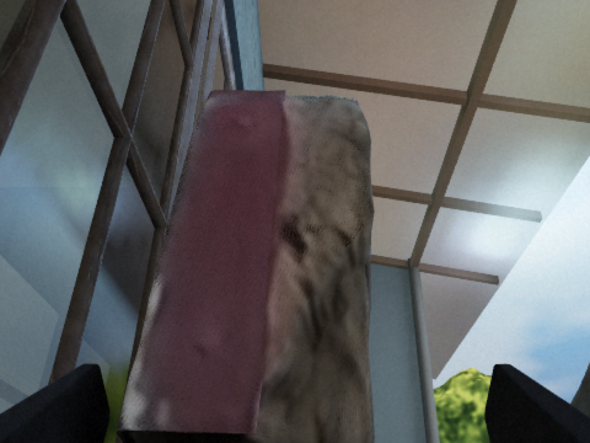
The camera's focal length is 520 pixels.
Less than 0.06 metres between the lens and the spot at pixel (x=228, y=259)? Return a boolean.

false

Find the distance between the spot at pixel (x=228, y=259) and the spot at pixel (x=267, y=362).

about 0.024 metres

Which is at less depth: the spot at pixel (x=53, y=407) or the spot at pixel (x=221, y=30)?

the spot at pixel (x=53, y=407)

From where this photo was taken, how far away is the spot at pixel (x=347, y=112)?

about 0.139 metres

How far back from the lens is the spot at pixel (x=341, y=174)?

about 0.121 metres

